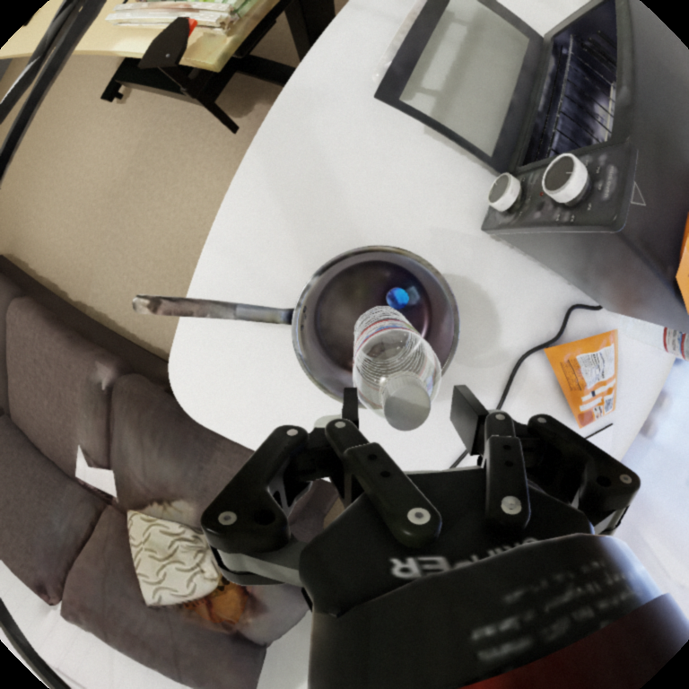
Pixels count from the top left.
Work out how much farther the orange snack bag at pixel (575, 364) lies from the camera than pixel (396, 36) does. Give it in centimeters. 11.2 centimeters
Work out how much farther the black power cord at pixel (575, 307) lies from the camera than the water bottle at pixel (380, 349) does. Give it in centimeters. 14.5 centimeters
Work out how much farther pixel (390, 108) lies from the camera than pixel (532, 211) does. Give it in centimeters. 6.9 centimeters
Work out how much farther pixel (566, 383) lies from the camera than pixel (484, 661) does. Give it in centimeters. 33.8 centimeters
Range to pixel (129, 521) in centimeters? 82.6 centimeters
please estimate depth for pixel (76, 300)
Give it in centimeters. 110.9 centimeters
